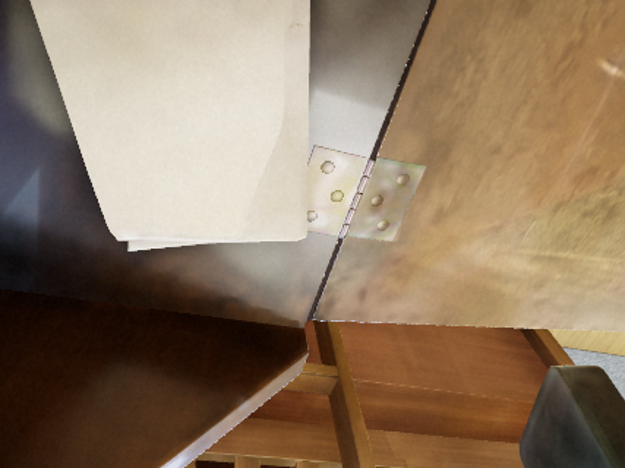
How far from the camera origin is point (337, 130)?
208mm

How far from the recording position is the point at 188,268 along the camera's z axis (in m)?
0.23

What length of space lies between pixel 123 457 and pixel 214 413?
0.04m

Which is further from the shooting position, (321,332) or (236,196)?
(321,332)

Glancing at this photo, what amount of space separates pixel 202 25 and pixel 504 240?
0.20 metres

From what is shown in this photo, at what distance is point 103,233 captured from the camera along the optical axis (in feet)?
0.71

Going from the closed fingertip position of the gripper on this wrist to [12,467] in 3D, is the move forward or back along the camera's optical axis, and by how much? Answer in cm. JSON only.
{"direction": "forward", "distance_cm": 7.6}

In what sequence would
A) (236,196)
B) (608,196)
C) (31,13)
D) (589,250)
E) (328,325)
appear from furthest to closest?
1. (328,325)
2. (589,250)
3. (608,196)
4. (236,196)
5. (31,13)

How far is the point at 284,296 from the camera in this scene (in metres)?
0.25

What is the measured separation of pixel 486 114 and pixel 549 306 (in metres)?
0.16

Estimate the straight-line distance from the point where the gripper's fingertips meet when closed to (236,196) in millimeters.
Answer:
134

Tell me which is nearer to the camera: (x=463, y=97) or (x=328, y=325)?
(x=463, y=97)

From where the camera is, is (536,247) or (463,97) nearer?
(463,97)

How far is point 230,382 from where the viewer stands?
0.722ft

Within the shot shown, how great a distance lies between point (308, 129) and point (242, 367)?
0.382ft

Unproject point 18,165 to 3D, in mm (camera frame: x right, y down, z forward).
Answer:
(-122, -28, 196)

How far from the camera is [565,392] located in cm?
6.5

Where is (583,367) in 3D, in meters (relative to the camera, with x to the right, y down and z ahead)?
(0.038, 0.019, 0.068)

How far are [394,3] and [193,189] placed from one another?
4.30 inches

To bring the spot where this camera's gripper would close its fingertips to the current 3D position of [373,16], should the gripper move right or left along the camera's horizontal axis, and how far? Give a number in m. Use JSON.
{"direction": "right", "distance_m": 0.033}

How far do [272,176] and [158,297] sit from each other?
3.53 inches

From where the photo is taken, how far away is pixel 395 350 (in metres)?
1.14

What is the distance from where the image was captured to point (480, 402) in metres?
1.11

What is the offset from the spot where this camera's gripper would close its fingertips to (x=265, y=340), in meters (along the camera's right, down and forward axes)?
(-0.015, 0.035, 0.166)

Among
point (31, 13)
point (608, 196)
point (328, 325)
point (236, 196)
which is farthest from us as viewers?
point (328, 325)

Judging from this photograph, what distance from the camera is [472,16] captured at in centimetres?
19.4

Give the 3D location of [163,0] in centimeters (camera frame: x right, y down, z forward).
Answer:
(-5.1, -8.0, 16.4)
